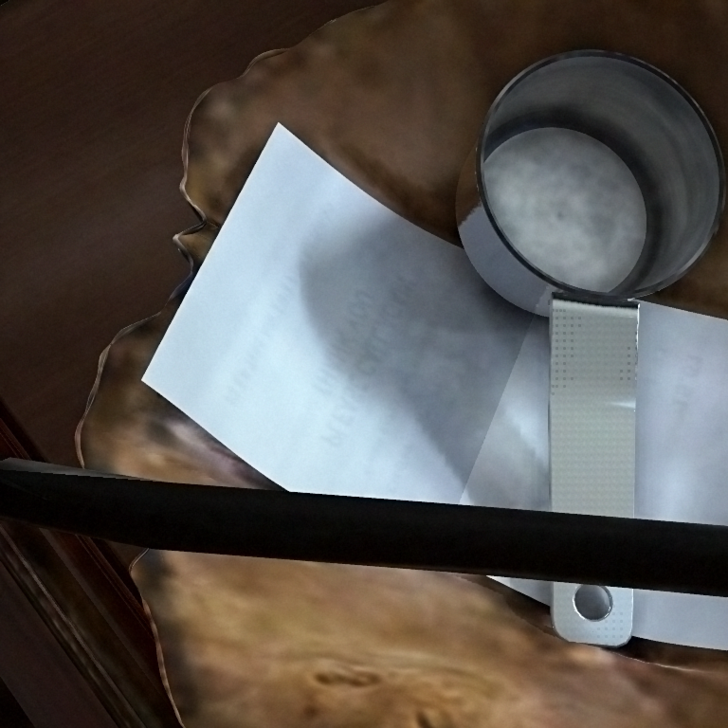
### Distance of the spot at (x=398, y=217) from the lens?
about 0.522m

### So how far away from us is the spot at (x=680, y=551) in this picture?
about 0.179m

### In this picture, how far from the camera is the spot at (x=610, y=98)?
about 0.514m

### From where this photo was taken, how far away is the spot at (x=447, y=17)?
about 0.534m

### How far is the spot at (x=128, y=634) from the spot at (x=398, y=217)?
about 0.106m

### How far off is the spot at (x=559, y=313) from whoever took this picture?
about 0.484m

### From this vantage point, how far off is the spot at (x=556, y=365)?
about 0.482m

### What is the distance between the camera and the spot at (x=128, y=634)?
about 0.485m

